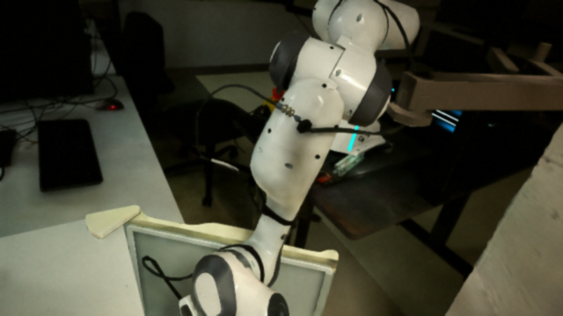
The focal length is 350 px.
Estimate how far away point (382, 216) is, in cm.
80.9
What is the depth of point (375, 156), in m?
1.023
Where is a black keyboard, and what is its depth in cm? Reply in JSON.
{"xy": [72, 168], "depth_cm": 108.9}
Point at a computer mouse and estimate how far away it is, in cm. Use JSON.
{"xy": [103, 105], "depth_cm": 145.9}
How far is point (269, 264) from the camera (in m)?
0.644
